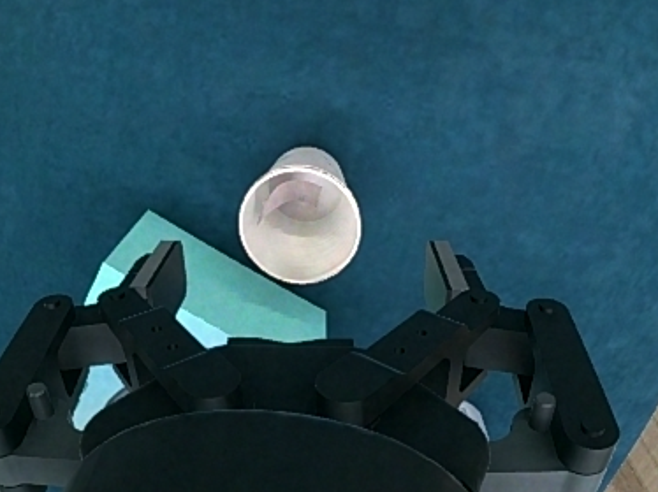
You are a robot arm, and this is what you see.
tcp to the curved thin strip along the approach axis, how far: 190 mm
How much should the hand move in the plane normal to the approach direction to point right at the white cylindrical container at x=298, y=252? Left: 13 mm, down: 69 mm
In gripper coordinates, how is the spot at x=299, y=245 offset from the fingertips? Left: 13 mm, down: 68 mm, forward: 159 mm
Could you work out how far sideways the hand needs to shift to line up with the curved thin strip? Left: 18 mm
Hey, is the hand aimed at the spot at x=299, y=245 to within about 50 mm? No
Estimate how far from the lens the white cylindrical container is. 362 mm
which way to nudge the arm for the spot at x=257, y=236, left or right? Left
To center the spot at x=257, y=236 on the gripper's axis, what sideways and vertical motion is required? Left: 38 mm, down: 52 mm
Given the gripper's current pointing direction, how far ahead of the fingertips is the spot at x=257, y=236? 138 mm
